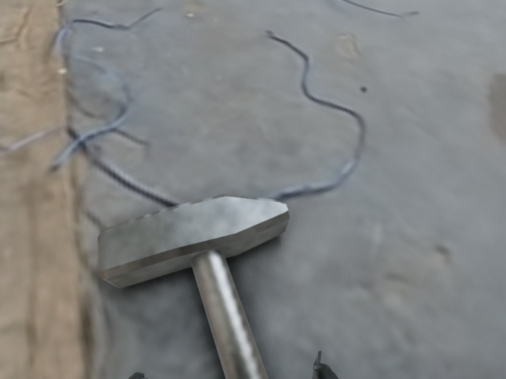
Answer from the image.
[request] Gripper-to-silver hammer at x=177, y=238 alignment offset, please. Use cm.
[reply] 2.5 centimeters to the left and 1.8 centimeters up to line up with the silver hammer at x=177, y=238.
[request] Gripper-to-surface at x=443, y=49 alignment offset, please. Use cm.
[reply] 17.4 centimeters to the right and 10.3 centimeters up to line up with the surface at x=443, y=49.
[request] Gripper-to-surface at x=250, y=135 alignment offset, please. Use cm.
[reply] 0.9 centimeters to the right and 4.7 centimeters up to line up with the surface at x=250, y=135.
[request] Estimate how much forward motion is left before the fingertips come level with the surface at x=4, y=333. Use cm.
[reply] Estimated 4.1 centimeters.
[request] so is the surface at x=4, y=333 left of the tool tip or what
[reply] yes
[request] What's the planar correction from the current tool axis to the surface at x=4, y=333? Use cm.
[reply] To center the surface at x=4, y=333 on the tool axis, the gripper moves 10.2 centimeters to the left and 2.2 centimeters down.
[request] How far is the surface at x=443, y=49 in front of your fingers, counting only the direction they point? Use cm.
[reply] Still 21.4 centimeters.
